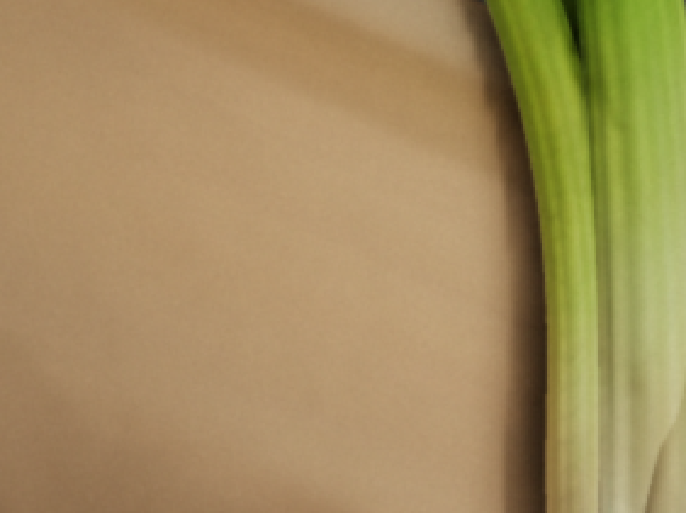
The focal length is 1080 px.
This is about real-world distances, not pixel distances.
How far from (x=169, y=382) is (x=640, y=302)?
0.124 metres

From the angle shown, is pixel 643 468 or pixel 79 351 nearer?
pixel 643 468

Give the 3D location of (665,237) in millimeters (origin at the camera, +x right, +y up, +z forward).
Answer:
(77, 5, 255)

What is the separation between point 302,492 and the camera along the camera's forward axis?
28.5 cm

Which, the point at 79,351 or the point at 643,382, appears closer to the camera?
the point at 643,382

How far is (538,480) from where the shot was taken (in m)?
0.282

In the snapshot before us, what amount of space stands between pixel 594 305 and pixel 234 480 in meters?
0.105

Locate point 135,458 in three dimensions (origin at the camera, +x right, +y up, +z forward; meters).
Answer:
(-0.055, -0.054, 0.288)

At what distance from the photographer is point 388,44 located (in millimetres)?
295

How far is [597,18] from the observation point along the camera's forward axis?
0.268m

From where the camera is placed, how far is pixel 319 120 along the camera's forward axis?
0.294m

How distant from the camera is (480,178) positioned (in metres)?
0.291

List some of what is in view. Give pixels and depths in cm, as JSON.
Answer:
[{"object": "green celery", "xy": [670, 407], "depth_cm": 24.9}]

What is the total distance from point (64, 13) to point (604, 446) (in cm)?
18.3

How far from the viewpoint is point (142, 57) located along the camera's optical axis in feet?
0.978

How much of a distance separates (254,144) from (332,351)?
5.9 cm

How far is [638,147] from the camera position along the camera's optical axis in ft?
0.851
